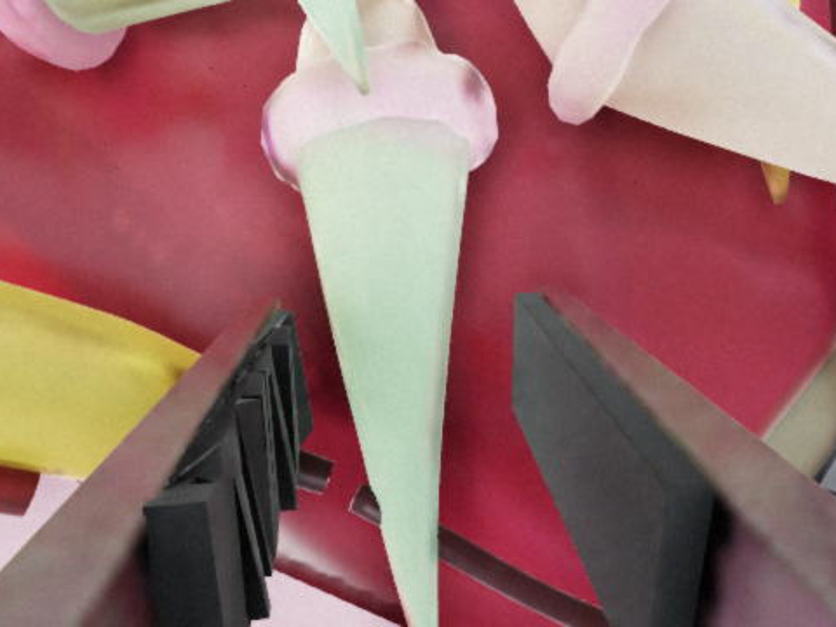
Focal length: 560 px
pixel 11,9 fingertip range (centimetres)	8.1
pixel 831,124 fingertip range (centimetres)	7.4
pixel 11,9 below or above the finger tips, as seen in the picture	above
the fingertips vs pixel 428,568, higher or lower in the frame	higher
